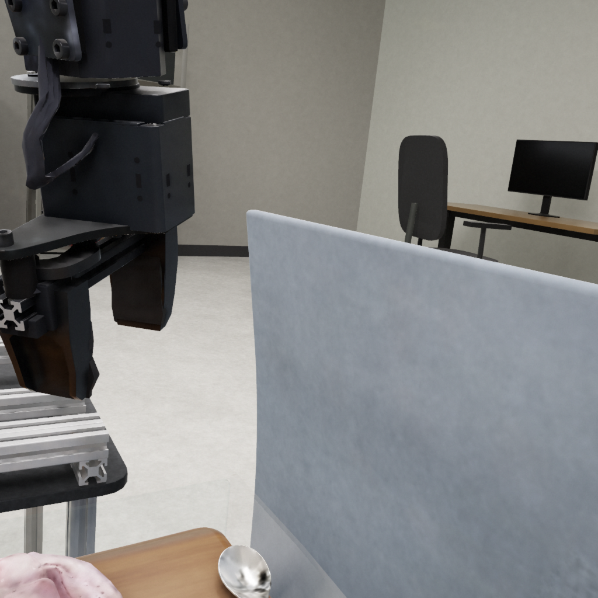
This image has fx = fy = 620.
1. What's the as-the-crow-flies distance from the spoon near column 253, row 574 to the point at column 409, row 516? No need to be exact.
9 centimeters
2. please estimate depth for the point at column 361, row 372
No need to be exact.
37 centimeters
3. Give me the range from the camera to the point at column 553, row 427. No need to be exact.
27 centimeters
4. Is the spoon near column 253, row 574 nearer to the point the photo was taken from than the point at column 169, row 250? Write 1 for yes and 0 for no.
0
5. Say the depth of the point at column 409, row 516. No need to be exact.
35 centimeters
